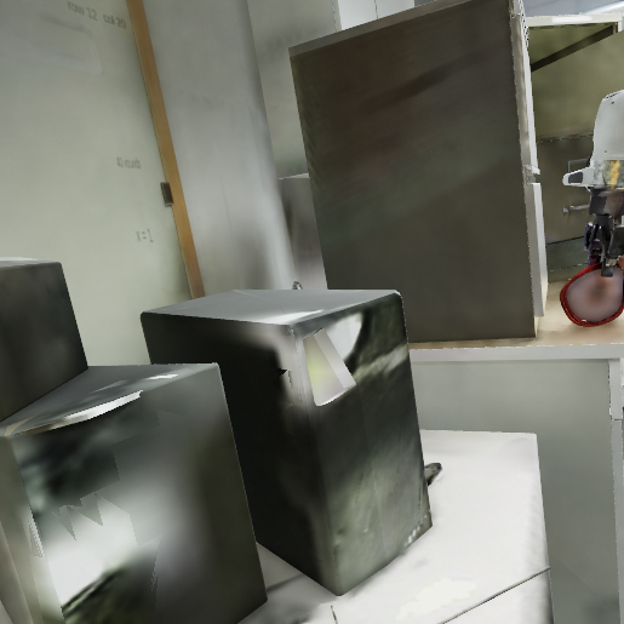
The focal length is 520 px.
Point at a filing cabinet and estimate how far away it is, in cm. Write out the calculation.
Position in the image: (417, 84)
Edges: (404, 11), (456, 340)
Apparent size = √((456 - 404)² + (340 - 11)²) = 333 px
Real size ≈ 67.8 cm
Depth = focal length × real size / apparent size = 520 × 67.8 / 333 = 105.9 cm
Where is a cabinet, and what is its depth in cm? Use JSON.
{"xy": [619, 476], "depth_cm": 103.5}
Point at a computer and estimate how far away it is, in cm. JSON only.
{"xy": [73, 511], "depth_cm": 51.0}
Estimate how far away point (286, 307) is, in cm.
73.3
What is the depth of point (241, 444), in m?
0.763
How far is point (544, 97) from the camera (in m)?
1.459
